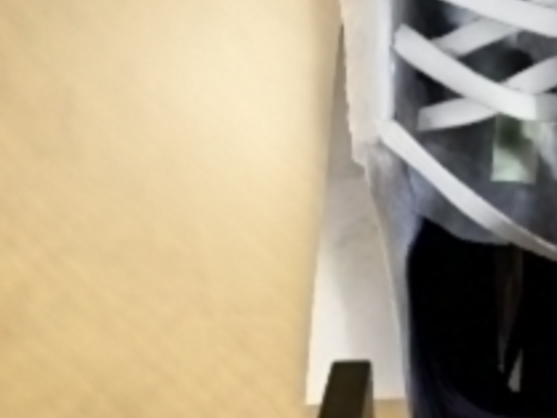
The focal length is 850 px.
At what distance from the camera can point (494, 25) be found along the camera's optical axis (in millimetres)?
174

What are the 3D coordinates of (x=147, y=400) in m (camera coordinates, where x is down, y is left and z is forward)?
(0.076, 0.051, 0.345)

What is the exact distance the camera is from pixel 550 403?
9.79 inches

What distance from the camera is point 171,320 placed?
0.331 m

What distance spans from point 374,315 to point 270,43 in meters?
0.098

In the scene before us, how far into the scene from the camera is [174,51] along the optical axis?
29.9 centimetres

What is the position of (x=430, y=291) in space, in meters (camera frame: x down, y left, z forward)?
(0.026, -0.047, 0.258)

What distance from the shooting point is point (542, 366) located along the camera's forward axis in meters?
0.247

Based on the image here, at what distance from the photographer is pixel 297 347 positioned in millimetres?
317

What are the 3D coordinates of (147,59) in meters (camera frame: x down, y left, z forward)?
(-0.051, 0.043, 0.303)

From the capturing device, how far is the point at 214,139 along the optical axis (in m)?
0.303

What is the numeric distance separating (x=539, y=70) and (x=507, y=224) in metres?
0.033

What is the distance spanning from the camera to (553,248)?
0.559 ft

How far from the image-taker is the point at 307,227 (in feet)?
0.990
